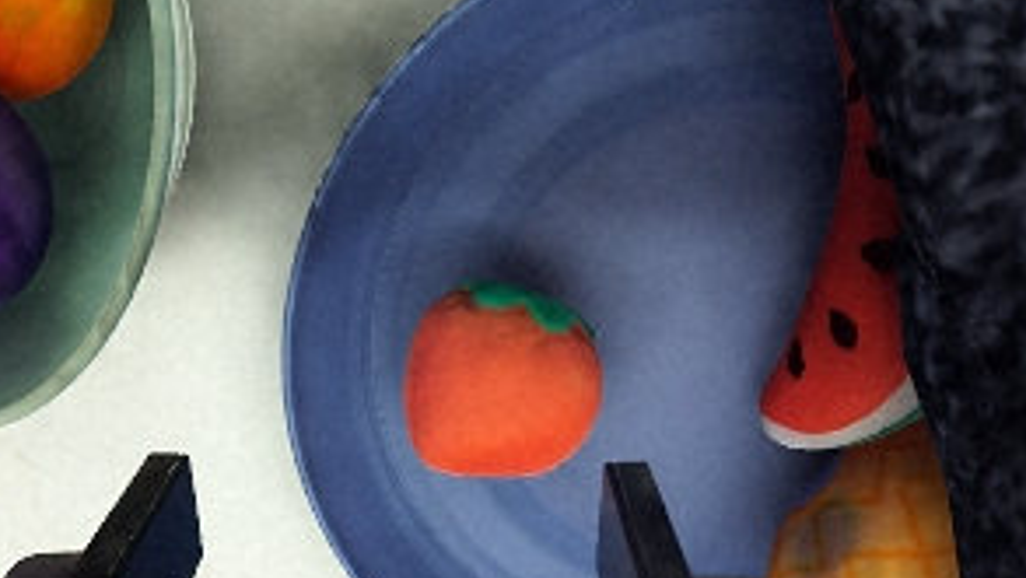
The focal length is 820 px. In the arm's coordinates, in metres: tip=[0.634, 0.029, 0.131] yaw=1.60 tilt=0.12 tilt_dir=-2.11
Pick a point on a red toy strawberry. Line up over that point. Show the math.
Red toy strawberry: pixel (520, 362)
Spot straight below the gripper: (443, 365)
Offset right in the picture ≈ 0.017 m
Offset up in the picture ≈ 0.002 m
Picture right, in the arm's axes = (cos(yaw), sin(yaw)) = (cos(1.60), sin(1.60)) = (-0.029, 1.000)
Picture up, in the arm's axes = (-sin(yaw), cos(yaw)) = (-1.000, -0.029)
Move = offset right × picture right + offset up × picture up = 0.017 × (-0.029, 1.000) + 0.002 × (-1.000, -0.029) = (-0.002, 0.017) m
Goal = tip + move = (0.634, 0.029) + (-0.002, 0.017) = (0.632, 0.046) m
Length of the move = √((-0.002)² + 0.017²) = 0.017 m
Lined up before moving (within 0.02 m)? 0.017 < 0.02, so yes
